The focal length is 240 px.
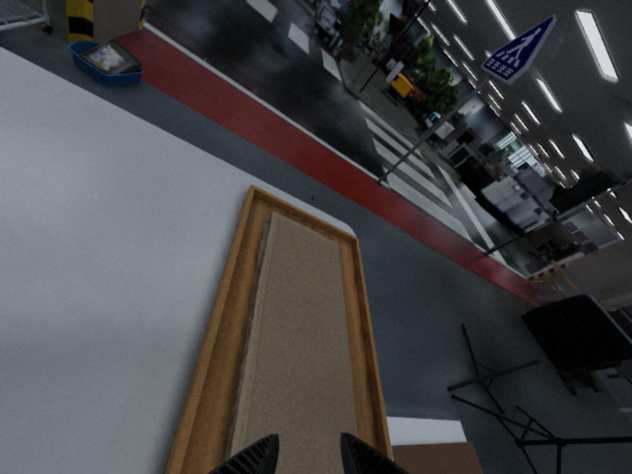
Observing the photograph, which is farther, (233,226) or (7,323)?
(233,226)

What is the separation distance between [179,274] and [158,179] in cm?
15.7

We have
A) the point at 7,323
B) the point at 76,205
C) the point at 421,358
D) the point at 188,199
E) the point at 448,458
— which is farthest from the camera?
the point at 421,358

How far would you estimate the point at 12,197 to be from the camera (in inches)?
9.78

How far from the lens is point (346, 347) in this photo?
368 mm

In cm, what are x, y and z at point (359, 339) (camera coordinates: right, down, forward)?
(7.3, 17.2, 40.7)

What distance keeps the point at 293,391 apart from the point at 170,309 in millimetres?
169

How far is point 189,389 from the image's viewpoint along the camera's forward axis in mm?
239

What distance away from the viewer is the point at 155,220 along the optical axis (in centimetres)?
32.3

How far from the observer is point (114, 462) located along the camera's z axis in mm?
194

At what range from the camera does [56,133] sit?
1.014ft

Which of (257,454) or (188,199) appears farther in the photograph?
(188,199)

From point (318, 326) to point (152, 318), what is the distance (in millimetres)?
206

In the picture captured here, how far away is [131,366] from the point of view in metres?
0.23

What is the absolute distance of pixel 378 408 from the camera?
33.9 cm

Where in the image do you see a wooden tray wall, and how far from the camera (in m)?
(212, 331), 0.266 m

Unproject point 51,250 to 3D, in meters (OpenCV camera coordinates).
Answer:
(-0.266, 0.014, 0.243)

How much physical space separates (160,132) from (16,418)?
0.39 m
